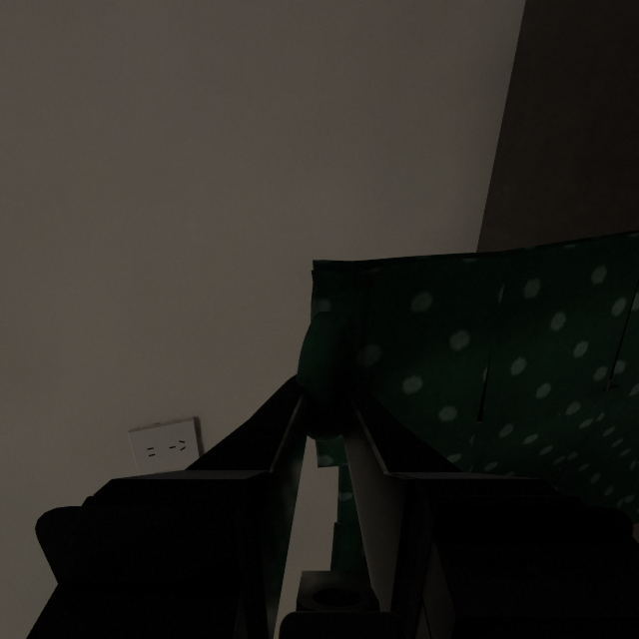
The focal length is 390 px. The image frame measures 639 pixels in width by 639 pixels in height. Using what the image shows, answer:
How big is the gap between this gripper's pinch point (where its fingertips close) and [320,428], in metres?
0.017

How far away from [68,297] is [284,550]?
1.540 ft

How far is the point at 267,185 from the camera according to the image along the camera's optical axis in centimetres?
48.1

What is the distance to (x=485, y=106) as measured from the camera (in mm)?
531

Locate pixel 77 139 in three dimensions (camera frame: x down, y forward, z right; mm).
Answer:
(-184, 401, -247)

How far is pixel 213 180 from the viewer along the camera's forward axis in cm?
45.8

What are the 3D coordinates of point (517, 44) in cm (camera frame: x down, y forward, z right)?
(-35.5, 50.5, 25.5)

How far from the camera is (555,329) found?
0.171m

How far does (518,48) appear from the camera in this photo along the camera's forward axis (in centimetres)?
50.5

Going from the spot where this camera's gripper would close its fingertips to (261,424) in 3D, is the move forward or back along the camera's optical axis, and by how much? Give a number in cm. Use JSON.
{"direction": "back", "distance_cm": 4.0}

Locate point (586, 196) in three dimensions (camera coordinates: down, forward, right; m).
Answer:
(-0.141, 0.448, 0.305)

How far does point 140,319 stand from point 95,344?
63 millimetres

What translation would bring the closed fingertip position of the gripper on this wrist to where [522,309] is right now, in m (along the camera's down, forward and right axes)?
(-0.027, 0.022, 0.080)

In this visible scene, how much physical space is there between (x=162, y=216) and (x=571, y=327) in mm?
427

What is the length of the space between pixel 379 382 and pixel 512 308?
0.203 ft

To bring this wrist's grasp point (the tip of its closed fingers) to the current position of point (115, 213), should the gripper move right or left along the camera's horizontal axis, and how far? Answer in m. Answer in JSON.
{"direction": "left", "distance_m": 0.231}

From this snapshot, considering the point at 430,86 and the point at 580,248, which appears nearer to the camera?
the point at 580,248

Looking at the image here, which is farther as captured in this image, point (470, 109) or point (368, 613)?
point (470, 109)

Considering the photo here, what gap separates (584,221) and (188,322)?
0.500 m

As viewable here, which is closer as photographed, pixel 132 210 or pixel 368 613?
pixel 368 613

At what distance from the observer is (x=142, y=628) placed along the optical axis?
0.184 feet

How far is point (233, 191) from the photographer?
47.1 centimetres

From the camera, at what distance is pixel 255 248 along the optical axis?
0.509 m

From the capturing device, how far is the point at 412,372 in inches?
6.16

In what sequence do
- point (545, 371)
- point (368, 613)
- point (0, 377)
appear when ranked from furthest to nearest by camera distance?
point (0, 377), point (545, 371), point (368, 613)

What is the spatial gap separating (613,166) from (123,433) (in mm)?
690

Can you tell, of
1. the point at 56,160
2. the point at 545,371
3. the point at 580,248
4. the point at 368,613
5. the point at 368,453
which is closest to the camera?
the point at 368,613
